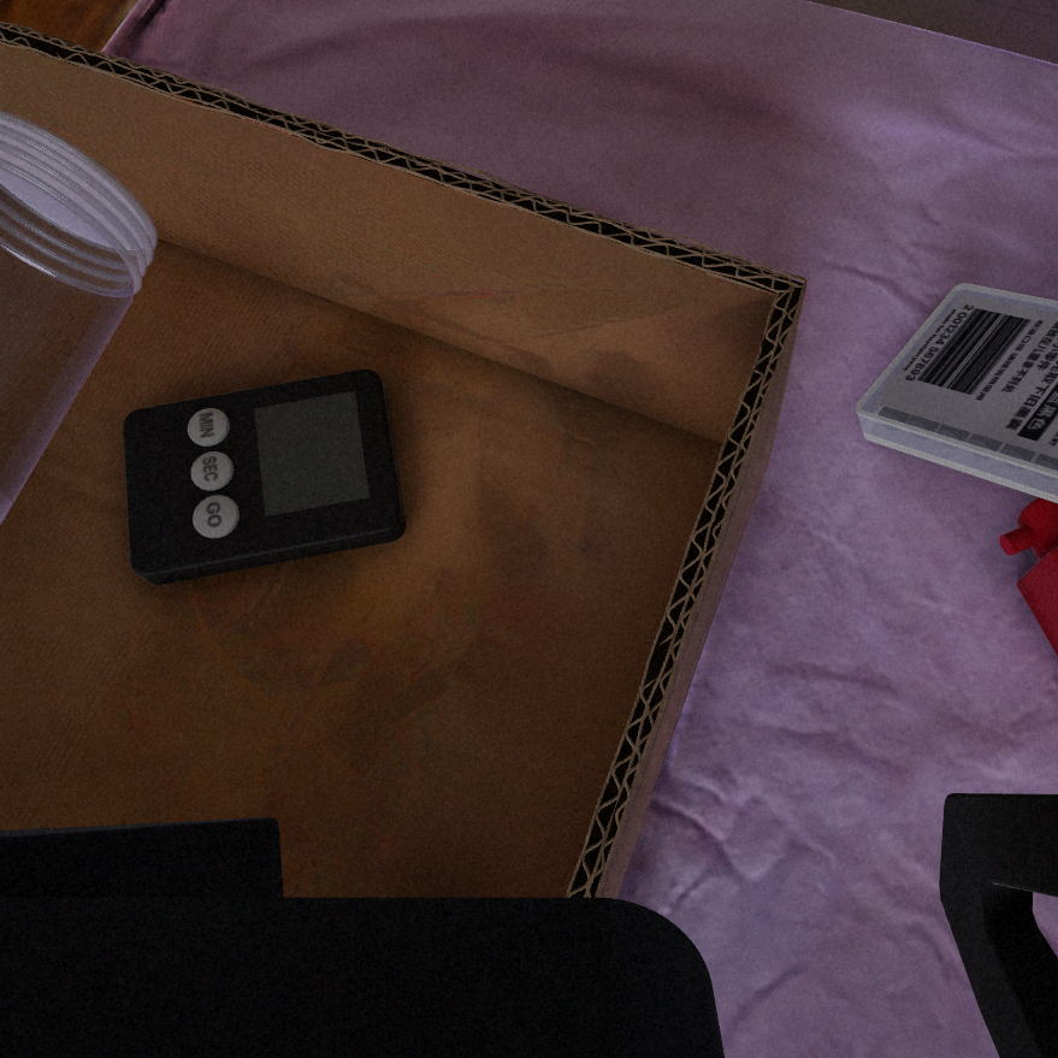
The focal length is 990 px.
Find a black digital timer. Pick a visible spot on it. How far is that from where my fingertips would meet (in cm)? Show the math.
Where the fingertips would meet: at (611, 855), depth ≈ 12.9 cm
Black digital timer: at (276, 445), depth ≈ 24.8 cm
Ahead = object depth - fingertip depth = 24.8 - 12.9 = 11.9 cm
Right of the fingertips ≈ -8.4 cm
Down from the fingertips ≈ -7.1 cm
Total distance = √(ahead² + right² + down²) = √(11.9² + (-8.4)² + (-7.1)²) = 16.2 cm
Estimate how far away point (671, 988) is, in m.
0.04
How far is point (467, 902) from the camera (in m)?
0.05
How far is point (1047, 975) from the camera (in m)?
0.11
